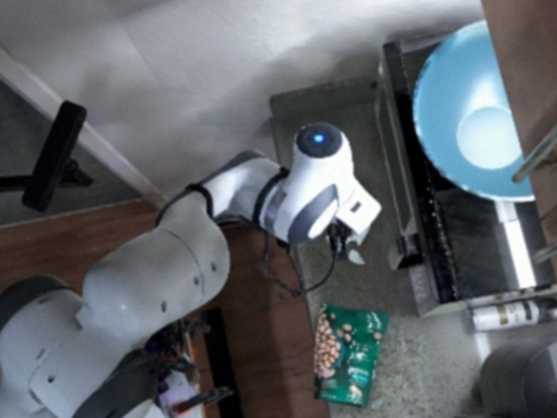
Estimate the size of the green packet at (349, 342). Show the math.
Actual size ~ 20.0 cm
Opposite edges: (339, 403), (355, 309)
Size in pixels = sqrt((355 - 339)**2 + (403 - 309)**2) = 95 px
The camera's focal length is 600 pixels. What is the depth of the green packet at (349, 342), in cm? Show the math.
Depth = focal length * actual size / size in pixels = 600 * 20.0 / 95 = 126.3 cm
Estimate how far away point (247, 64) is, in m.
1.121
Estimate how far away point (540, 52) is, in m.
0.600
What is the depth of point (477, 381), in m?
1.237
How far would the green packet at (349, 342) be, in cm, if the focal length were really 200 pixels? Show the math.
Depth = focal length * actual size / size in pixels = 200 * 20.0 / 95 = 42.1 cm
